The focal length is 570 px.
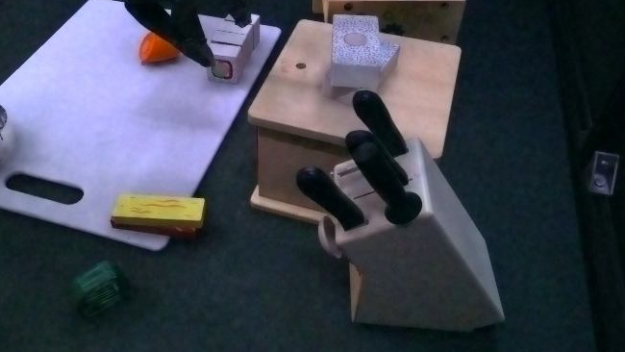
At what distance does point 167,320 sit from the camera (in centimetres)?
43.8

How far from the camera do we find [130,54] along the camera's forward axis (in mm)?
665

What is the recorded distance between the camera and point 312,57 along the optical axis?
0.499 m

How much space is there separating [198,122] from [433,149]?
0.865ft

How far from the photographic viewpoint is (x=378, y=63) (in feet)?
1.392

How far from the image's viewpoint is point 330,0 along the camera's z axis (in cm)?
53.4

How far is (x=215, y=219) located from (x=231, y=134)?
0.114 meters

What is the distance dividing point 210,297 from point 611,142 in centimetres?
36.9

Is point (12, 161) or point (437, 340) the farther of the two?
point (12, 161)

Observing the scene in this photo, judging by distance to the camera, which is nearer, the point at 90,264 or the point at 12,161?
the point at 90,264

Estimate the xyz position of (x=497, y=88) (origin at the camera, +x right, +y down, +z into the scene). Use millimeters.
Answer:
(205, -99, 661)

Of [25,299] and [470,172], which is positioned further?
[470,172]

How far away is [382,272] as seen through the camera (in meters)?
0.393

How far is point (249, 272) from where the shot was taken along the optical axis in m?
0.473

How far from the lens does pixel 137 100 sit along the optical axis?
60.7cm

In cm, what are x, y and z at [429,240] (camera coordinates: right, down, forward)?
(7.2, 4.0, 36.7)

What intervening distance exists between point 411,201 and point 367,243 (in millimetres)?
41
